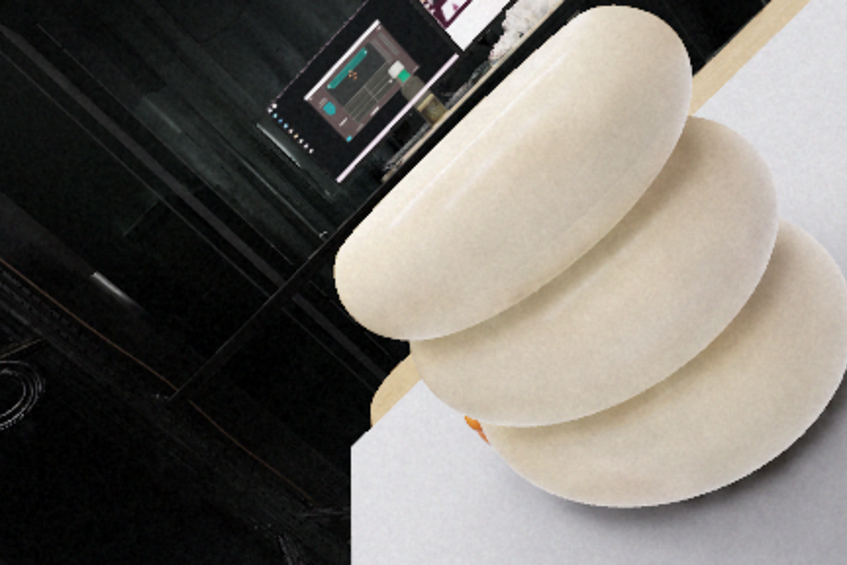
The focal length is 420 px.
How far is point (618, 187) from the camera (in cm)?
7.1
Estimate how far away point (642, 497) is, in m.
0.092
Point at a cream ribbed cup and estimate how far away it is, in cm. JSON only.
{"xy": [618, 291], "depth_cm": 7.6}
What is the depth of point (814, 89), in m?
0.181
